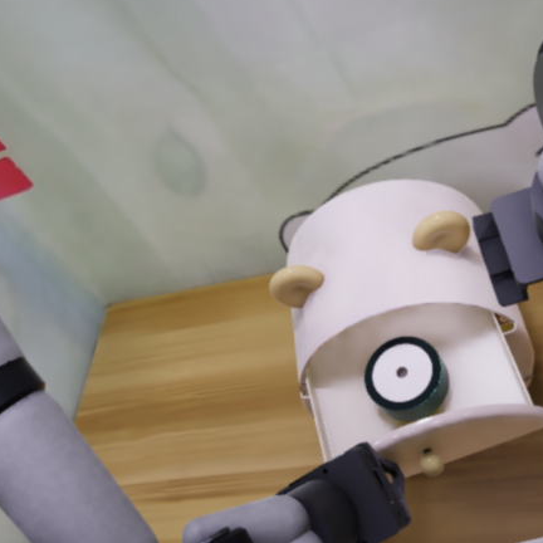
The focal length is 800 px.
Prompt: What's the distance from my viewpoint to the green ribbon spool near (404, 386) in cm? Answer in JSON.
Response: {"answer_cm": 70.7}

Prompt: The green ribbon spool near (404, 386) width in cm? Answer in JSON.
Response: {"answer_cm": 7.6}

